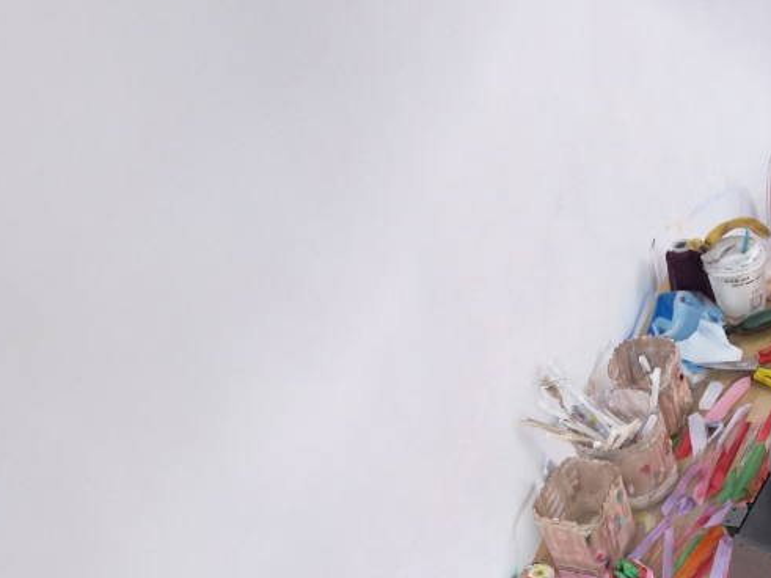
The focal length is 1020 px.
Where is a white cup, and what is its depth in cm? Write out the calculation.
Location: (746, 288)
Edge pixels: (716, 301), (765, 291)
Apparent span = √((765 - 716)² + (301 - 291)²) = 50 px
Real span ≈ 6.9 cm
Distance = focal length · real span / apparent span = 1020 · 6.9 / 50 = 140.8 cm
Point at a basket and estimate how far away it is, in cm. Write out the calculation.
Location: (577, 501)
Edge pixels: (540, 530), (629, 504)
Apparent span = √((629 - 540)² + (530 - 504)²) = 93 px
Real span ≈ 11.1 cm
Distance = focal length · real span / apparent span = 1020 · 11.1 / 93 = 121.7 cm
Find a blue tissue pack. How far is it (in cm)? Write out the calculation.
Location: (675, 324)
Edge pixels: (652, 316), (725, 316)
Apparent span = 725 - 652 = 73 px
Real span ≈ 10.3 cm
Distance = focal length · real span / apparent span = 1020 · 10.3 / 73 = 143.9 cm
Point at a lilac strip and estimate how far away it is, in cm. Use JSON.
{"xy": [724, 558], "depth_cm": 114.5}
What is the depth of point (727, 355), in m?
1.42
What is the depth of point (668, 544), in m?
1.19
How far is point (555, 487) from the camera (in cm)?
122.4
